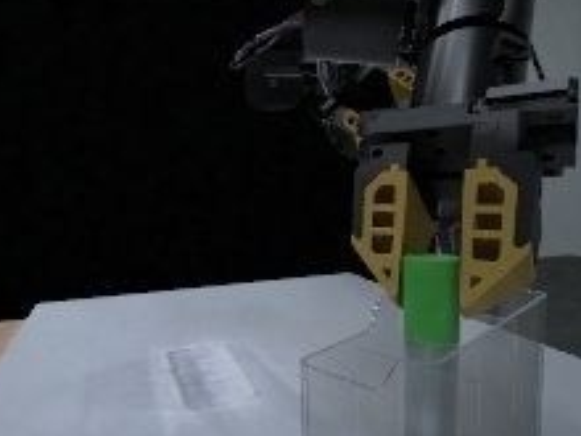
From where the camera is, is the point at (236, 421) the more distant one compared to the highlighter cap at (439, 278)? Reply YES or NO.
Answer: YES
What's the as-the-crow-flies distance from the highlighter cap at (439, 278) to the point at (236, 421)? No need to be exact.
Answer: Roughly 7 inches
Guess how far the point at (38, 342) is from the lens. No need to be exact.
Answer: Roughly 18 inches
